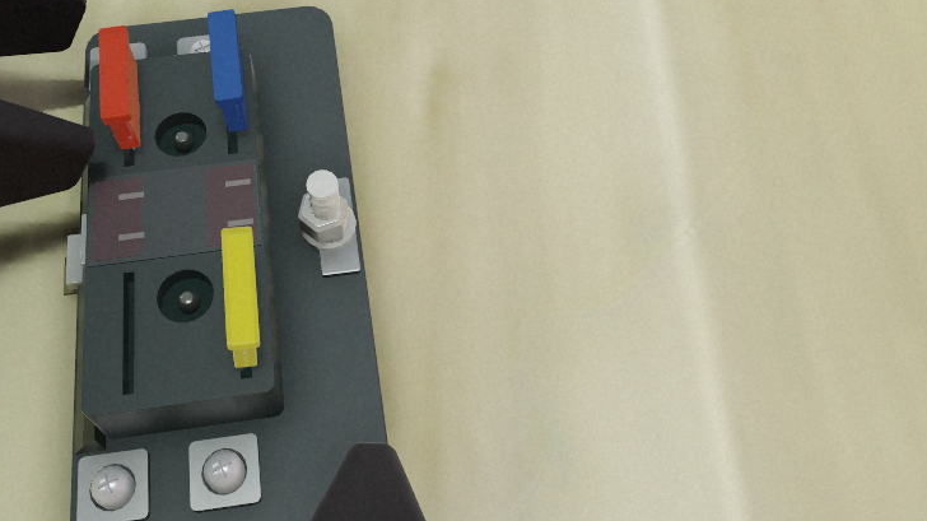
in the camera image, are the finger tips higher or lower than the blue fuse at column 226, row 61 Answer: Lower
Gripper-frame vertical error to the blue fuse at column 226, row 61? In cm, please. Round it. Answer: Up by 3 cm
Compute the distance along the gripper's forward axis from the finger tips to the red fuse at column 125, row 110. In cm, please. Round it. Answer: 6 cm
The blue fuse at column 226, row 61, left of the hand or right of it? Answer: Left
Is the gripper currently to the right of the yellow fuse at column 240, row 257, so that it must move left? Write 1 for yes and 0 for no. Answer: 1
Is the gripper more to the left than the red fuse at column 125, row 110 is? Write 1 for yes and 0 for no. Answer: 0
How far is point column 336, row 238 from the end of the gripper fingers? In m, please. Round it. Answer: 0.06 m
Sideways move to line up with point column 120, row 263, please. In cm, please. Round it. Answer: Left by 4 cm
